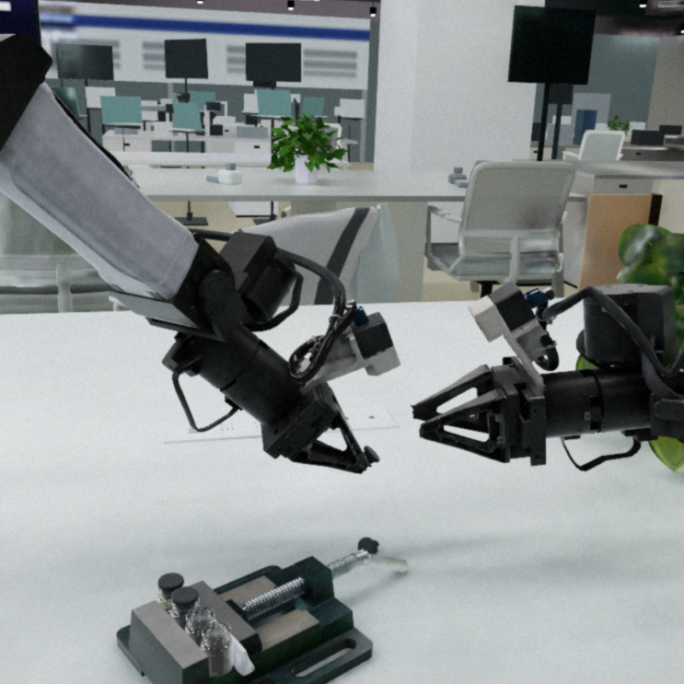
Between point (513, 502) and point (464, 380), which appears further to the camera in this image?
point (513, 502)

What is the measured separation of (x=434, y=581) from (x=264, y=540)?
0.166 m

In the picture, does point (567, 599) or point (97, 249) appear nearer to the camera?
point (97, 249)

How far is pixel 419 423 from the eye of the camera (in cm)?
101.6

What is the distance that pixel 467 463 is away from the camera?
2.976ft

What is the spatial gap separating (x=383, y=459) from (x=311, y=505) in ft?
0.452

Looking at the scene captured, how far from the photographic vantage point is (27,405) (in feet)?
3.379

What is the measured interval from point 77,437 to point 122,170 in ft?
1.669

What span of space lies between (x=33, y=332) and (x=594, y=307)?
1010mm

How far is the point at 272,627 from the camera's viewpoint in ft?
1.893

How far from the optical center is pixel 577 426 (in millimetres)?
665

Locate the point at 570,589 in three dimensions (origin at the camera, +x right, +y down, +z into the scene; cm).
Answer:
(20.0, 21.7, 67.8)

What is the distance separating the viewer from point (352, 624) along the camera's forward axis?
604mm

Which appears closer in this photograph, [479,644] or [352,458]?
[479,644]

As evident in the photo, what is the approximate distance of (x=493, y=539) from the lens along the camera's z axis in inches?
29.56

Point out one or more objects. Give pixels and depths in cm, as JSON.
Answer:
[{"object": "clear glass vial", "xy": [218, 651], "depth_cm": 52.1}, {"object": "black bench vise", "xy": [166, 643], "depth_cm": 52.9}]

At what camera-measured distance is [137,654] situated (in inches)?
22.10

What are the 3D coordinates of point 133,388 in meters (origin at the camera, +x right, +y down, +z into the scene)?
(-0.298, 0.067, 1.099)
